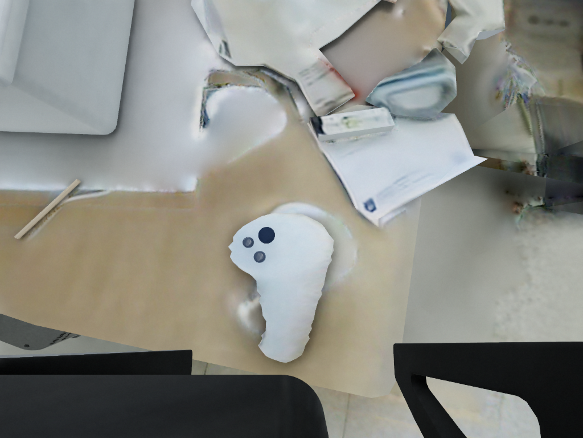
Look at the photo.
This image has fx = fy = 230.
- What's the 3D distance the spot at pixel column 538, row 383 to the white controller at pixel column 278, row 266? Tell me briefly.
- My estimate is 17.2 centimetres.
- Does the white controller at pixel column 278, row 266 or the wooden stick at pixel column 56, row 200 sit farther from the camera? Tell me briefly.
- The more distant is the wooden stick.
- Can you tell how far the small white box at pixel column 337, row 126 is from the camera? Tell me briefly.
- It's about 23.5 centimetres away.
